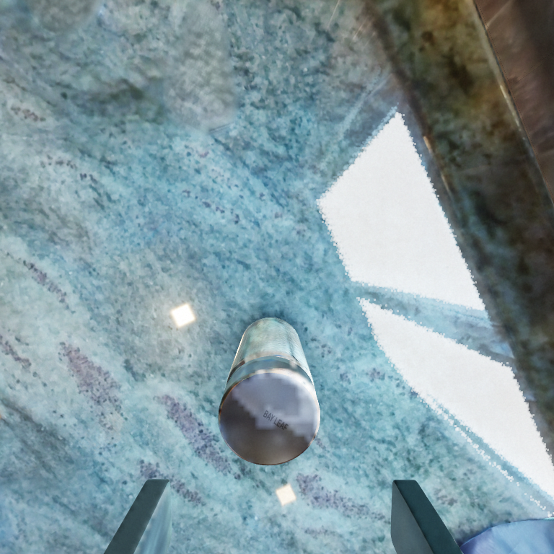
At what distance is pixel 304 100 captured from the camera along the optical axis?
18.8 centimetres

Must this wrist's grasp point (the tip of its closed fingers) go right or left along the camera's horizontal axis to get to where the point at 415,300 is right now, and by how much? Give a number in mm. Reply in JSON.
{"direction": "right", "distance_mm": 106}

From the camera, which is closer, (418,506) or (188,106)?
(418,506)

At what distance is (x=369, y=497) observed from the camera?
21.3cm

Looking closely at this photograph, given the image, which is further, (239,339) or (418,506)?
(239,339)

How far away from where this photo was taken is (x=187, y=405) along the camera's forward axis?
20.4 cm

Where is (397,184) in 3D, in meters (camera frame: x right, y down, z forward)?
(0.090, -0.069, 0.194)

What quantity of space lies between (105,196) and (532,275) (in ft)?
1.084

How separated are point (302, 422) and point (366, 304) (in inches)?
4.50

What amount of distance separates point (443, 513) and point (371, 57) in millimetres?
363

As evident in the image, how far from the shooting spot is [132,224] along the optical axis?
0.192 m

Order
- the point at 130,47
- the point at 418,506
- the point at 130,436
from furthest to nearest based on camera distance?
the point at 130,436
the point at 130,47
the point at 418,506

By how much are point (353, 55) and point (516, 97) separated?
121 mm

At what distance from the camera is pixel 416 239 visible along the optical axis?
0.649 ft

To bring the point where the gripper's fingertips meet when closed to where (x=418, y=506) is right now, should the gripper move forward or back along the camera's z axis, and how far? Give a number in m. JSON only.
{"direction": "back", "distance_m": 0.018}

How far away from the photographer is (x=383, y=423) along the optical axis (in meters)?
0.208

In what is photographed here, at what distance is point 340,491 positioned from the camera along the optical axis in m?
0.212

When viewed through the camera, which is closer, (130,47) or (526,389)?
(130,47)

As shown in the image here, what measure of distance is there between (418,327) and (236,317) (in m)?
0.143

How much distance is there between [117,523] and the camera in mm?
210

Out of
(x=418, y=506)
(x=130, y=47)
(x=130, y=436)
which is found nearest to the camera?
(x=418, y=506)

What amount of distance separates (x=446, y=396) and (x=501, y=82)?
241 mm

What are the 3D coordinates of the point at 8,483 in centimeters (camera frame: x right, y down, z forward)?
(-21.3, 16.4, 20.5)

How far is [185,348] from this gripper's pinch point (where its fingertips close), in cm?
13.4

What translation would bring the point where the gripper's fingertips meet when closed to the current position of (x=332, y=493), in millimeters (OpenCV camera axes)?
(45, 106, 124)

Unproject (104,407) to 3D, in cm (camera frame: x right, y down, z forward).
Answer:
(-13.4, 10.2, 20.2)

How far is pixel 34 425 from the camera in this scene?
0.663 ft
